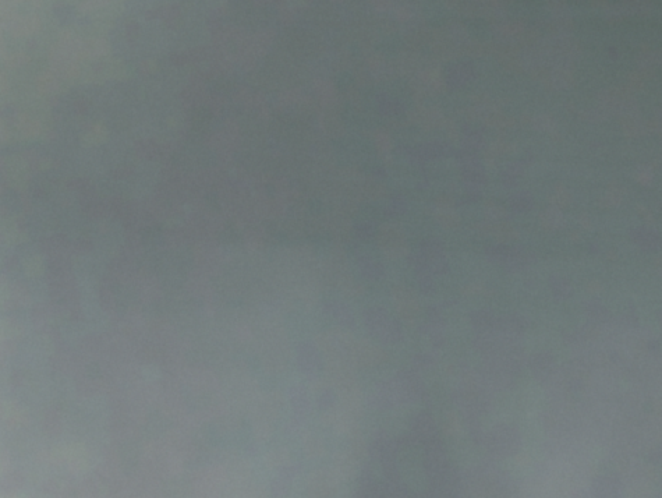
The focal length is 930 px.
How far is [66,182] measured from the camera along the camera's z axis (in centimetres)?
11.8

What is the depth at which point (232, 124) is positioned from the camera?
12.2 centimetres

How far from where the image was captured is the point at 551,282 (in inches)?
4.64

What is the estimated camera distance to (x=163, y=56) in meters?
0.124

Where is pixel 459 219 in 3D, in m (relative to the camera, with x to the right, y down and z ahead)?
(0.016, -0.003, 0.120)

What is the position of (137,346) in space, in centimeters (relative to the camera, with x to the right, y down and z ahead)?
(-2.4, 1.2, 11.3)

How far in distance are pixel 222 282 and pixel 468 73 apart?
0.042 metres

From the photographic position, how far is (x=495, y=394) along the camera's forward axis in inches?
4.46

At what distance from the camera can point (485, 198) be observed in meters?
0.121

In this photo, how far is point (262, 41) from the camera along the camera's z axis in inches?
4.95

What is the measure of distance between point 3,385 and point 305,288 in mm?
39

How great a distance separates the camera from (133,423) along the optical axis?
4.32 inches

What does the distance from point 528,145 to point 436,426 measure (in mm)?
38

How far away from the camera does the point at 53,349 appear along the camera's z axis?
11.2 cm

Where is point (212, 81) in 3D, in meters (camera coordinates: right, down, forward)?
(-0.016, -0.022, 0.124)
